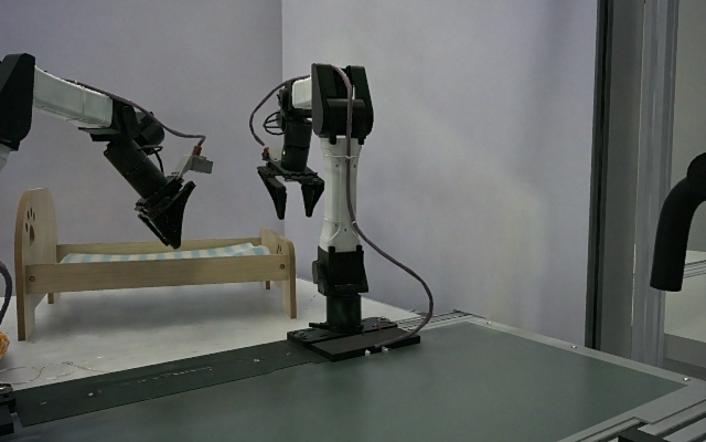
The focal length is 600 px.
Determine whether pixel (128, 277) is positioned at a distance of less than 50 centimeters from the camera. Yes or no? No
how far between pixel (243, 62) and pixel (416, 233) 78 centimeters
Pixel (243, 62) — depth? Roughly 175 centimeters from the viewpoint.
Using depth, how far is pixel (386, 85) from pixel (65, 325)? Straight line: 86 centimeters.
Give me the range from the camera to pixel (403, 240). I'd estimate 141 centimeters.
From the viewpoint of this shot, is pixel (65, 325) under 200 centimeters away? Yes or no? Yes
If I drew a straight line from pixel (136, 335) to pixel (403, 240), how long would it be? Roughly 62 centimeters in a straight line.
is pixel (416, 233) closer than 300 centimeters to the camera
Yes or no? Yes
